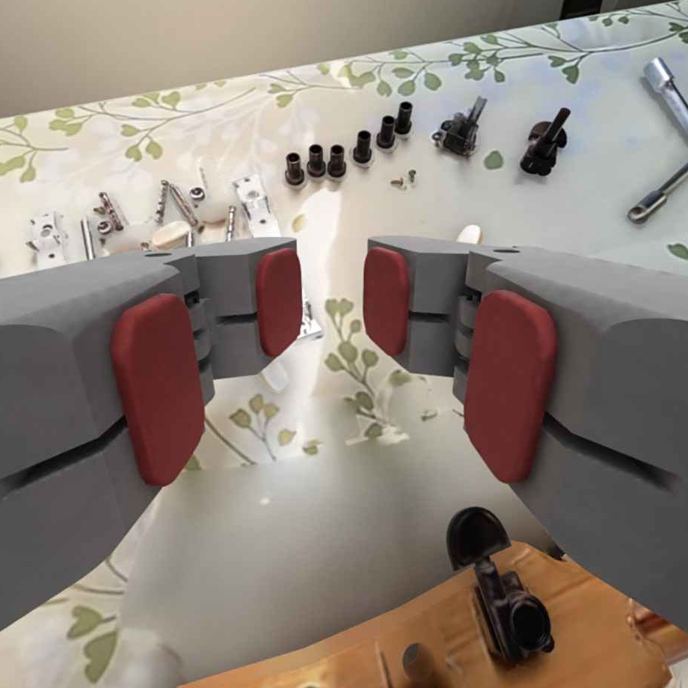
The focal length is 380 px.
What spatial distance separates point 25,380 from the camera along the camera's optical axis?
0.041m

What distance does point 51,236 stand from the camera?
18.9cm

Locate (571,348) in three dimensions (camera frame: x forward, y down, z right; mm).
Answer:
(50, 1, 30)

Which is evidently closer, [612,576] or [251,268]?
[612,576]

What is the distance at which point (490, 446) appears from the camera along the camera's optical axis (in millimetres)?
67

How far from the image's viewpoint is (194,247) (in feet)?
0.358

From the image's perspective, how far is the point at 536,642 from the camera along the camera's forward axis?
4.54 inches

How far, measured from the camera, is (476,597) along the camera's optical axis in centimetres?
12.6

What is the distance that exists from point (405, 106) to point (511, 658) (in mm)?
258

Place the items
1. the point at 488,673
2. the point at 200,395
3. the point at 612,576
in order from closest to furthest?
1. the point at 612,576
2. the point at 200,395
3. the point at 488,673

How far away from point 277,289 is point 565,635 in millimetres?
147

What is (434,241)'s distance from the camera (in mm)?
119

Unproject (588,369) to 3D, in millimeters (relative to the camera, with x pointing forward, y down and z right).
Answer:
(47, 3, 30)

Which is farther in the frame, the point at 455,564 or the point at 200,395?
the point at 455,564

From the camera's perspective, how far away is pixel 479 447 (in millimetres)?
72

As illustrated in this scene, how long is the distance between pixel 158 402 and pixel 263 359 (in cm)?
5.3

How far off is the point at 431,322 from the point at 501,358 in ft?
0.135
